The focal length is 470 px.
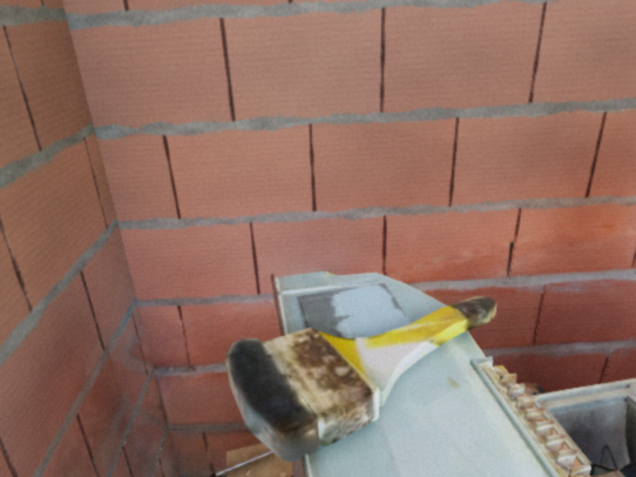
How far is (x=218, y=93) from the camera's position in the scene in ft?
2.973

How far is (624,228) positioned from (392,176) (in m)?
0.548

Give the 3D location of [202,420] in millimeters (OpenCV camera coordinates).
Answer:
(-318, 498, 1303)

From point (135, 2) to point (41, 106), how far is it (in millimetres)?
256

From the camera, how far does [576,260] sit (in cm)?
111.0

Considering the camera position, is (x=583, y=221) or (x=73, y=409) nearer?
(x=73, y=409)

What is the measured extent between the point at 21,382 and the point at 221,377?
24.08 inches

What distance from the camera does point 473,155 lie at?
0.984 m

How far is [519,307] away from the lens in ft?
3.823

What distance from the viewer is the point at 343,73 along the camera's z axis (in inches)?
35.35

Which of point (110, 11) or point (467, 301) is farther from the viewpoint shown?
point (110, 11)

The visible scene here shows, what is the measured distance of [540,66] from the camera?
2.980 feet

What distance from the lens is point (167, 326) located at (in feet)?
3.790

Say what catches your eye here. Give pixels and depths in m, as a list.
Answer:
- dirty brush [318, 392]: 0.250 m

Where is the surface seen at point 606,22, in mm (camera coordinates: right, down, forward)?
(536, -401, 876)

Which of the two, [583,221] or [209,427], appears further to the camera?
[209,427]

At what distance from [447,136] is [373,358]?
30.36 inches

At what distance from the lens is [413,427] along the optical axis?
0.251 meters
